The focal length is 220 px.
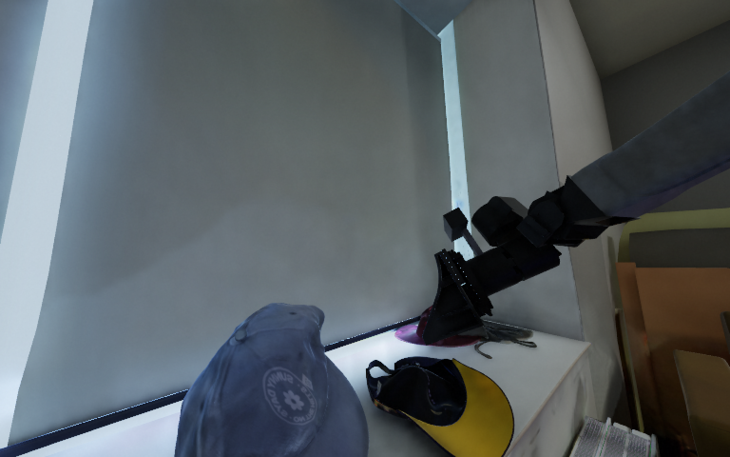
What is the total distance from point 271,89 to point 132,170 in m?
0.37

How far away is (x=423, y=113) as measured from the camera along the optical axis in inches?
41.58

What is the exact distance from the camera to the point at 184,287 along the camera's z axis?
1.360 feet

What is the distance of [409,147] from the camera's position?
94.9cm

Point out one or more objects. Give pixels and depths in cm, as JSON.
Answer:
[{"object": "navy cap", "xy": [451, 407], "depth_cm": 40.8}]

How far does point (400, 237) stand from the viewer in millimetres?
831

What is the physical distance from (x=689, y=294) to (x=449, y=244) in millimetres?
1032

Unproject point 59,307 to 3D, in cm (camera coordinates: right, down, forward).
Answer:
(-45.6, 11.8, 32.3)

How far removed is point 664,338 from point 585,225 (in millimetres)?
1439

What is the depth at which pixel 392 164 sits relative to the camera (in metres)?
0.85

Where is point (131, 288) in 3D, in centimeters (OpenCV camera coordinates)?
(-39.9, 10.3, 37.1)

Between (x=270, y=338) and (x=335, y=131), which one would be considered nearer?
(x=270, y=338)

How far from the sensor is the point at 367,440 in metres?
0.29

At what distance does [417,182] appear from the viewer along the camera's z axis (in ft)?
3.15

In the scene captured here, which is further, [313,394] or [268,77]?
[268,77]

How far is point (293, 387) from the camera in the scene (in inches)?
9.64

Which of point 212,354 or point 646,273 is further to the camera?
point 646,273

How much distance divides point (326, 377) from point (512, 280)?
0.28 meters
